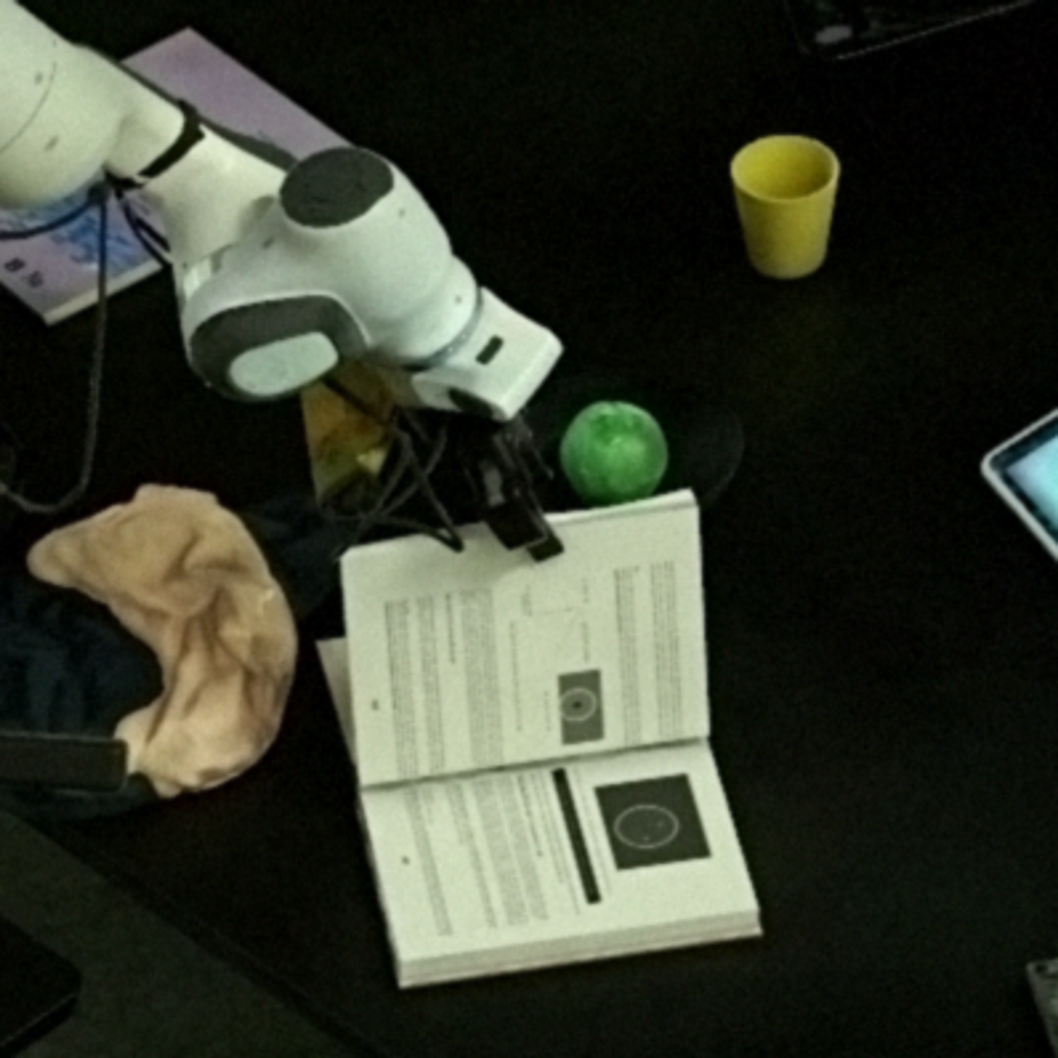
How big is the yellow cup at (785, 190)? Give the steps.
Real size ≈ 10.4 cm
Edges: (785, 136), (785, 279)
Apparent size = 279 - 136 = 143 px
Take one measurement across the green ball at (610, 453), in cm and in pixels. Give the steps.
Real size ≈ 7.2 cm
Edges: (563, 465), (664, 440)
Apparent size = √((664 - 563)² + (465 - 440)²) = 104 px
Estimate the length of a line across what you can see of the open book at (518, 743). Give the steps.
Real size ≈ 24.2 cm
Edges: (350, 768), (709, 715)
Apparent size = √((709 - 350)² + (768 - 715)²) = 363 px
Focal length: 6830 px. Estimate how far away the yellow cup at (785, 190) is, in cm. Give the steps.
Distance from the camera = focal length · real size / apparent size = 6830 · 10.4 / 143 = 496.7 cm
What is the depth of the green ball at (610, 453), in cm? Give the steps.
Distance from the camera = focal length · real size / apparent size = 6830 · 7.2 / 104 = 472.8 cm
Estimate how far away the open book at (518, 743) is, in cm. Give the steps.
Distance from the camera = focal length · real size / apparent size = 6830 · 24.2 / 363 = 455.3 cm
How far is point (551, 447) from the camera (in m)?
4.833
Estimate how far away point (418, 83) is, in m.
5.175
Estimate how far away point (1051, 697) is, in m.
4.622
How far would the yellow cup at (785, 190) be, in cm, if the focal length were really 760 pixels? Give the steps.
Distance from the camera = focal length · real size / apparent size = 760 · 10.4 / 143 = 55.3 cm
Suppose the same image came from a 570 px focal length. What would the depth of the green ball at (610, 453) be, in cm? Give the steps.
Distance from the camera = focal length · real size / apparent size = 570 · 7.2 / 104 = 39.5 cm
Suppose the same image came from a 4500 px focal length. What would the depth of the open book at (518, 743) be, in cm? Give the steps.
Distance from the camera = focal length · real size / apparent size = 4500 · 24.2 / 363 = 300.0 cm
